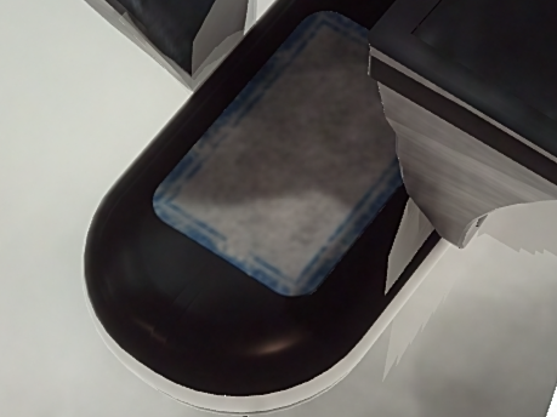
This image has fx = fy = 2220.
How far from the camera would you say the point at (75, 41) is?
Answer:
34.5 centimeters.
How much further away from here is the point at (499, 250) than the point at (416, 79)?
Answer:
13.7 centimeters.
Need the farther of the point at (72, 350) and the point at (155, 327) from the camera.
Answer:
The point at (72, 350).
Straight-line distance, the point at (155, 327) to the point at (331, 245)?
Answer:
2.2 centimeters.
